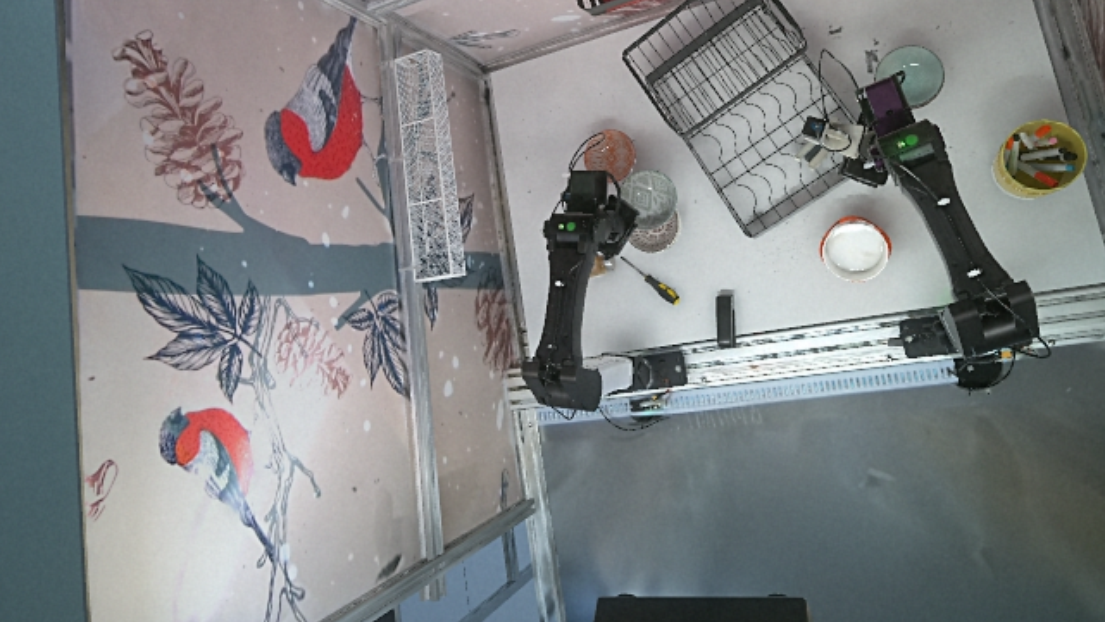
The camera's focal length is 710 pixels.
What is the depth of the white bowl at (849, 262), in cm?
132.5
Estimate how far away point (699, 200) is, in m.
1.48
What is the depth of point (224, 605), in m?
0.87
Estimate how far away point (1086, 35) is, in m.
1.28
